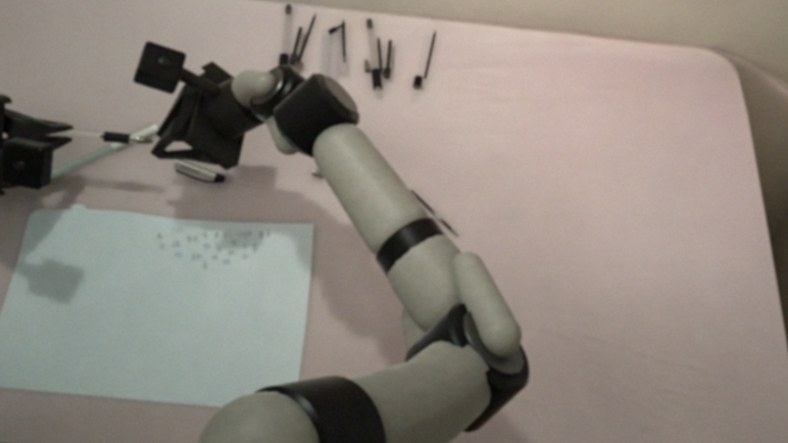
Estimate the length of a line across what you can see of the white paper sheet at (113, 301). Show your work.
Actual size ≈ 30.5 cm
Edge pixels: (7, 293), (305, 318)
Apparent size = sqrt((305 - 7)^2 + (318 - 293)^2) = 299 px
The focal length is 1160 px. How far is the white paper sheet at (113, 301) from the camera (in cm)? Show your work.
Distance = focal length * actual size / apparent size = 1160 * 30.5 / 299 = 118.3 cm
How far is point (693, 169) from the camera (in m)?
1.440
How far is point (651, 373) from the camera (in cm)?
125.1
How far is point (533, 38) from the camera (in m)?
1.541
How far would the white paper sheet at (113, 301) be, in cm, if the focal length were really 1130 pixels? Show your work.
Distance = focal length * actual size / apparent size = 1130 * 30.5 / 299 = 115.3 cm
